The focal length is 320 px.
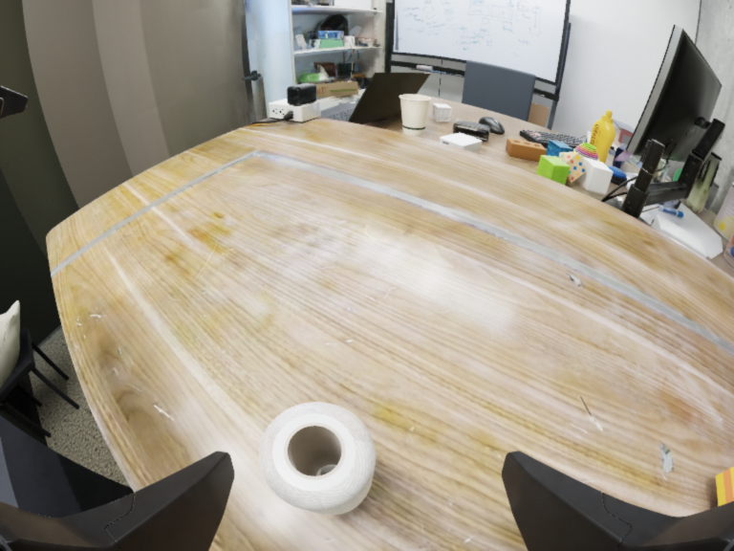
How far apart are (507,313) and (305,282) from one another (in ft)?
0.681

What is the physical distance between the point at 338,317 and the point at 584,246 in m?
0.354

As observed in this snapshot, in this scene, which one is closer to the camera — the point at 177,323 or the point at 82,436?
the point at 177,323

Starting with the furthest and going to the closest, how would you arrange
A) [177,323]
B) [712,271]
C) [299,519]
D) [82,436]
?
[82,436], [712,271], [177,323], [299,519]

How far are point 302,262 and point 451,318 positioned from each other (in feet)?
0.556

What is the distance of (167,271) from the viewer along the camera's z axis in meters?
0.334

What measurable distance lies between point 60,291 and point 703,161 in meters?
1.307

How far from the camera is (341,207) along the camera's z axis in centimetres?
42.9

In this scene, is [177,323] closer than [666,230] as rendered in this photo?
Yes

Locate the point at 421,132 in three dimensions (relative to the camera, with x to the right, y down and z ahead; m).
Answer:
(0.153, -0.398, 0.812)

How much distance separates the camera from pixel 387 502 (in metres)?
0.172

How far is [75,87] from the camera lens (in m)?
0.860

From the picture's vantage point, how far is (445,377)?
0.796 ft

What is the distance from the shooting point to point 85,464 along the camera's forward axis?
0.766 m

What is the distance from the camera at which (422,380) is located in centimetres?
24.1

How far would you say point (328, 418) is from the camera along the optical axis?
0.123 meters

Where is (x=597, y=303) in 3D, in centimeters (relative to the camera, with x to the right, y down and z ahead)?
(26.6, 3.2, 29.7)

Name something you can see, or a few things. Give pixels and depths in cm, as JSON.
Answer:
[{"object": "cream cup", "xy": [412, 106], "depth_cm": 75.7}, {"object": "black power adapter", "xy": [305, 96], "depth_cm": 71.1}, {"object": "white string spool", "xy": [322, 440], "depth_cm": 13.8}, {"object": "white block", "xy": [602, 174], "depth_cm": 59.2}]
